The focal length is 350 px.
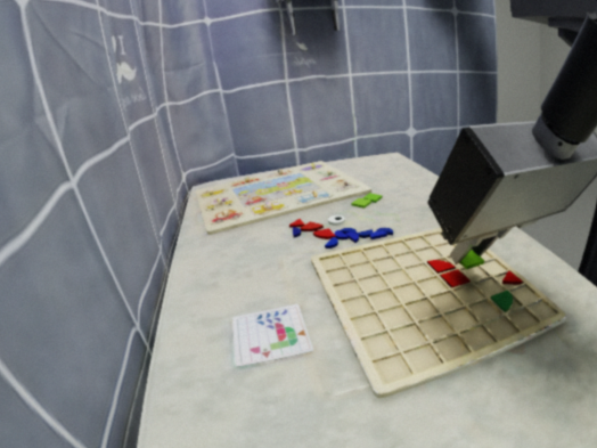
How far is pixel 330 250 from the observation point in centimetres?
45.6

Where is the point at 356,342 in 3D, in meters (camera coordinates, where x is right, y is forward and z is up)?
(0.051, 0.296, -0.104)

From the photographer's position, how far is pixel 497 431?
19.6 cm

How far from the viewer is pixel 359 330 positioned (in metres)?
0.314

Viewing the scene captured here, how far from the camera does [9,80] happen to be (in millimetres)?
166

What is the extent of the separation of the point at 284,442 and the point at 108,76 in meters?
0.393

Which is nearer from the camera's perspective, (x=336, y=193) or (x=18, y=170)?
(x=18, y=170)

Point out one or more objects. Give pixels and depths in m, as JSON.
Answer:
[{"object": "hen pattern card", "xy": [278, 341], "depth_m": 0.315}, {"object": "wooden vehicle puzzle board", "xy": [259, 196], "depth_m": 0.640}, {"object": "wooden grid board", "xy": [425, 337], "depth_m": 0.289}]

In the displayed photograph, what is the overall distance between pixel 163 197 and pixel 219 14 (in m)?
0.427

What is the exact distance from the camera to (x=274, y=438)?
0.736 feet

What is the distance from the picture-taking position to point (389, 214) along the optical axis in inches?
20.86

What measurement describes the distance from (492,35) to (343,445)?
1.022m

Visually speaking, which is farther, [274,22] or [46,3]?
[274,22]

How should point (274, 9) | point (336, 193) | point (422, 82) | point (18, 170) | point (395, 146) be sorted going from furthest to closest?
point (395, 146) → point (422, 82) → point (274, 9) → point (336, 193) → point (18, 170)

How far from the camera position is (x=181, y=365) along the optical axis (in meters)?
0.298

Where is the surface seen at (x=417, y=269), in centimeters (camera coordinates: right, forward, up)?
(13.7, 38.8, -5.2)

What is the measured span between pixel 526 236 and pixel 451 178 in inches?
11.39

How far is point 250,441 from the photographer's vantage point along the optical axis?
0.731 ft
